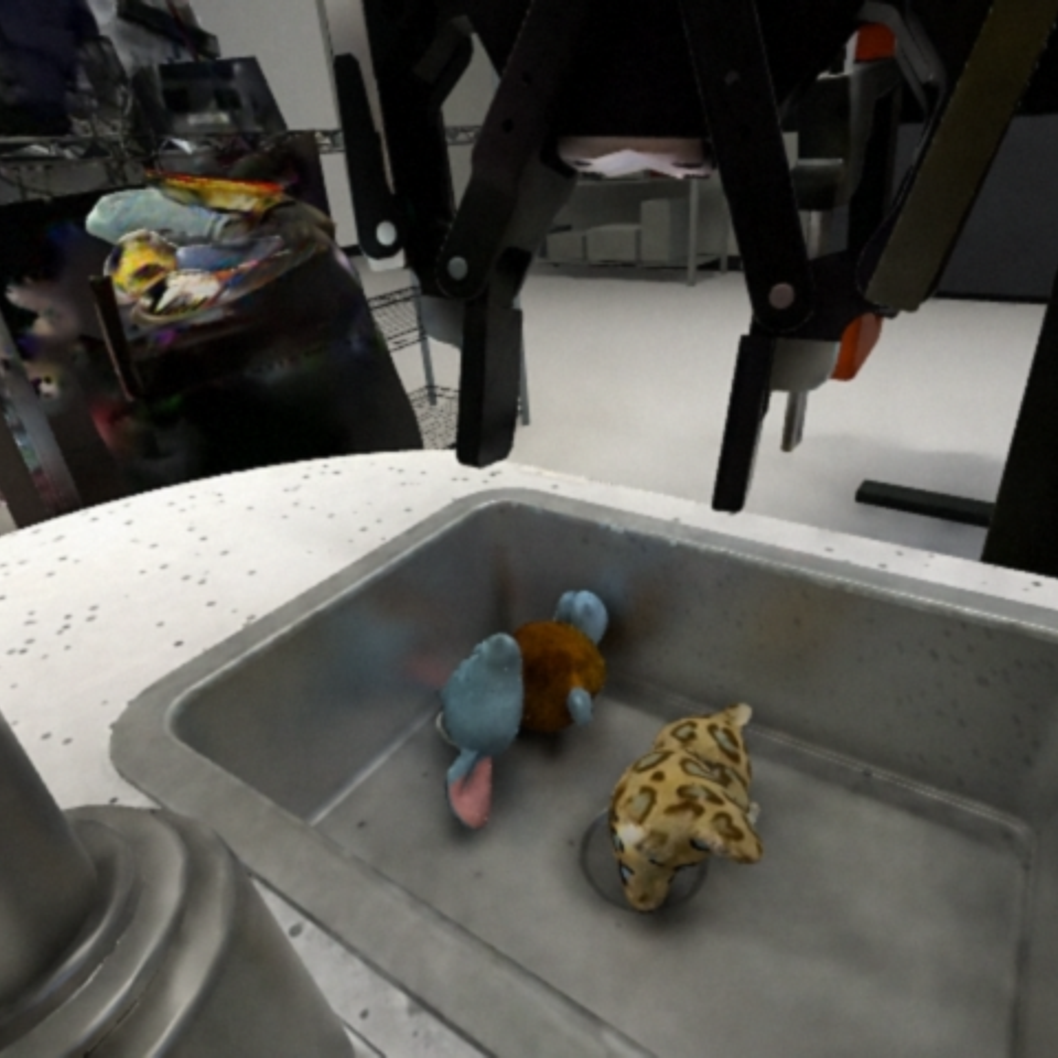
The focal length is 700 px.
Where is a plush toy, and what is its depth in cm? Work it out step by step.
Pixel: (552, 666)
Endpoints: (454, 762), (606, 613)
Size in the image = √((606 − 454)² + (762 − 613)²) = 213 px
Physical size ≈ 8.2 cm
Depth = focal length × physical size ÷ size in the image = 700 × 8.2 ÷ 213 = 26.9 cm
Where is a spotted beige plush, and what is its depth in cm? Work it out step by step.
Pixel: (653, 840)
Endpoints: (606, 833), (749, 789)
Size in the image = √((749 − 606)² + (833 − 789)²) = 150 px
Physical size ≈ 4.5 cm
Depth = focal length × physical size ÷ size in the image = 700 × 4.5 ÷ 150 = 21.0 cm
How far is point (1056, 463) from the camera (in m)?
0.383
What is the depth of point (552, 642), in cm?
27.1
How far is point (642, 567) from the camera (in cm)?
27.6
